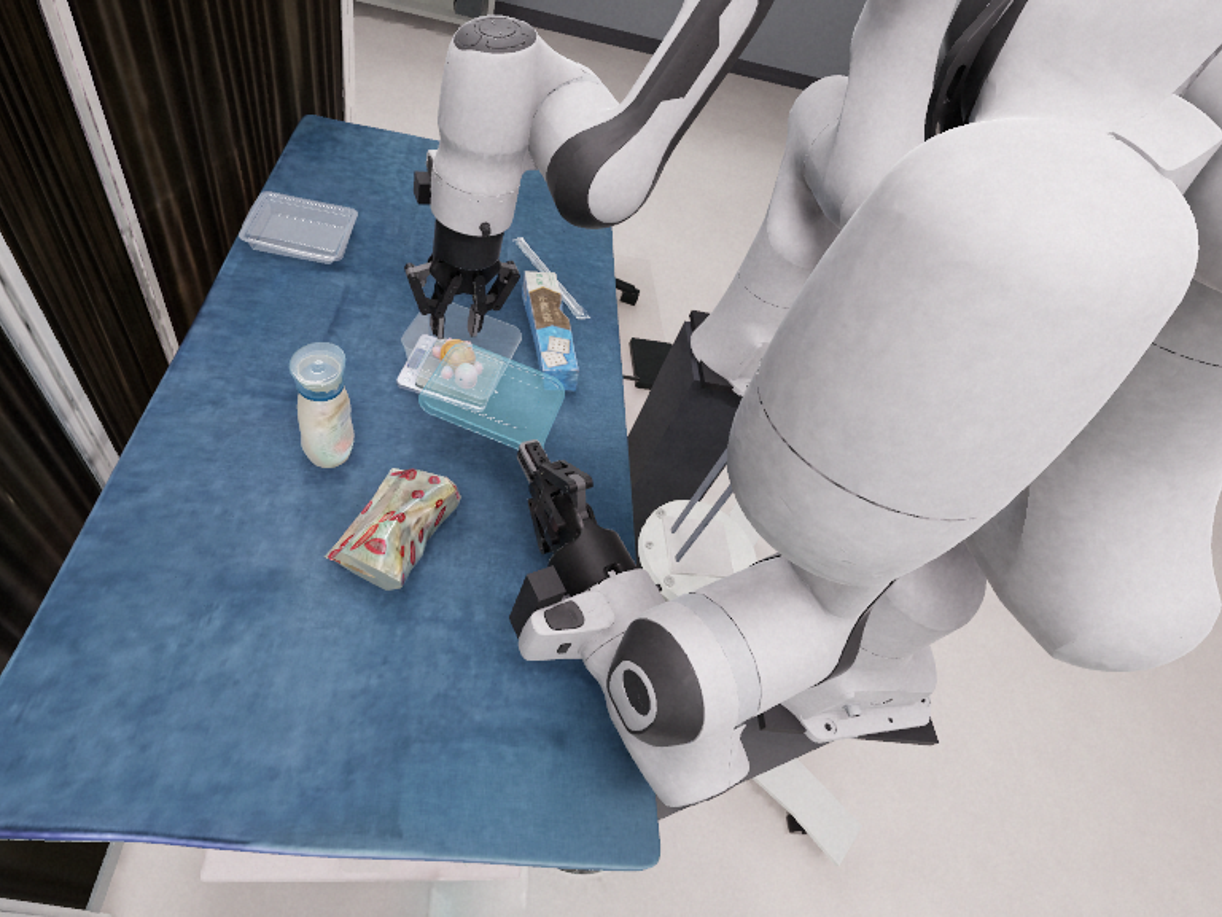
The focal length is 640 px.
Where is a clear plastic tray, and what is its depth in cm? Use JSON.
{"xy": [293, 225], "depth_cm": 95.1}
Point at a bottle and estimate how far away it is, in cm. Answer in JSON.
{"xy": [333, 416], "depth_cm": 68.3}
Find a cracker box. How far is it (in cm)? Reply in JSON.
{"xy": [549, 314], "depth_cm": 92.9}
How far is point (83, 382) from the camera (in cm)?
82.3
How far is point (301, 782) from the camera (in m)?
0.554
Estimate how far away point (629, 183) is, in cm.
56.4
